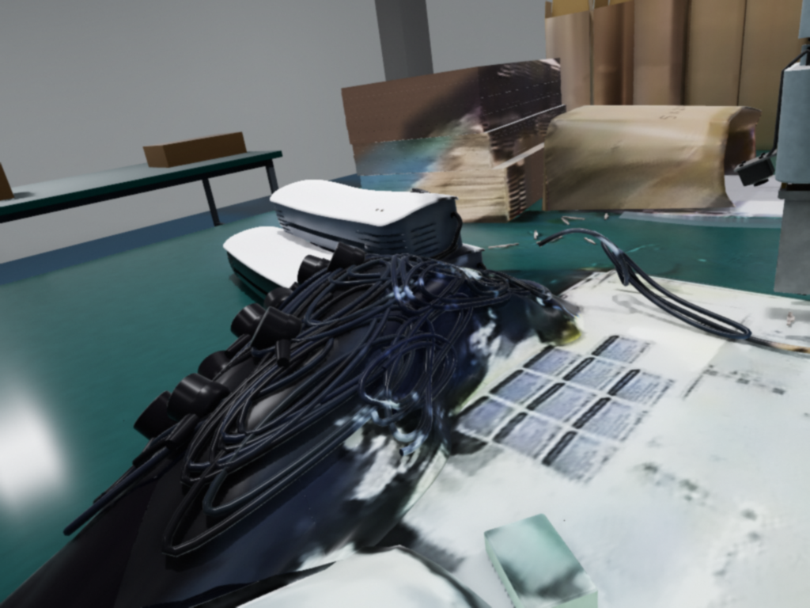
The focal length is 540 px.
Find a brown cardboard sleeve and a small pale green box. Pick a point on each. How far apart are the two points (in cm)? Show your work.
Brown cardboard sleeve: at (610, 146), depth ≈ 94.6 cm
Small pale green box: at (537, 583), depth ≈ 27.6 cm
Offset in the image plane ≈ 50.7 cm
Depth offset = 94.6 - 27.6 = 67.0 cm
Straight-line distance = √(offset in the image plane² + depth offset²) = √(50.7² + 67.0²) = 84.0 cm
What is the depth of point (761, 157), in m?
0.483
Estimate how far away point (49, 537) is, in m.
0.385
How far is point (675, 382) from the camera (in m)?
0.455
